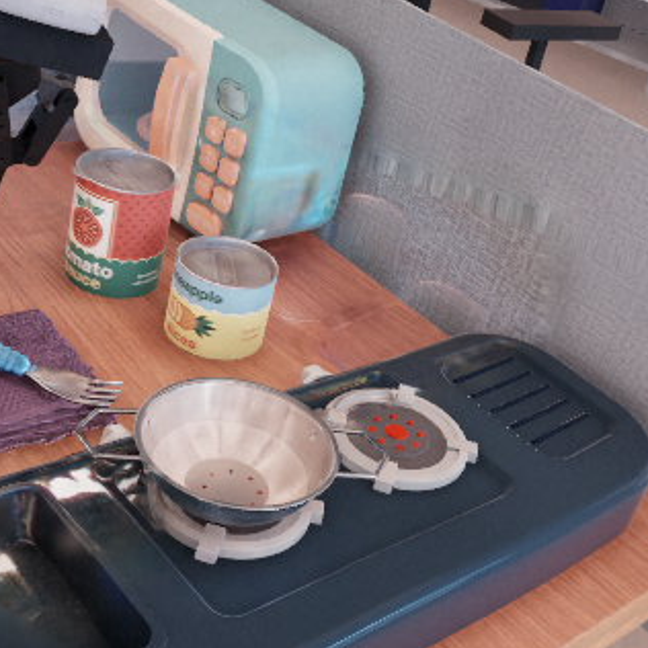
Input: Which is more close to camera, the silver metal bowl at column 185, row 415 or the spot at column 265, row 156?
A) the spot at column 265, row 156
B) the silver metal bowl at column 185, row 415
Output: B) the silver metal bowl at column 185, row 415
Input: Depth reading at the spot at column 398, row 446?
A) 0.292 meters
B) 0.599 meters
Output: B) 0.599 meters
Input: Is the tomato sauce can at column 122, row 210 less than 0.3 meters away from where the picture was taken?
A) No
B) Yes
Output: A) No
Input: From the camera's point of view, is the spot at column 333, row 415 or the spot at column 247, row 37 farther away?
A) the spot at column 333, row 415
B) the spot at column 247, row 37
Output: B) the spot at column 247, row 37
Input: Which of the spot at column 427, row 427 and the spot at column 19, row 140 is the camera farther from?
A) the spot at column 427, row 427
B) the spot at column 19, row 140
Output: B) the spot at column 19, row 140
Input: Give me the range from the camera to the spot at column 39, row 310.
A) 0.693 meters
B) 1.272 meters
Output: A) 0.693 meters
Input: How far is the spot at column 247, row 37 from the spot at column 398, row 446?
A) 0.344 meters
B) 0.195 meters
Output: A) 0.344 meters
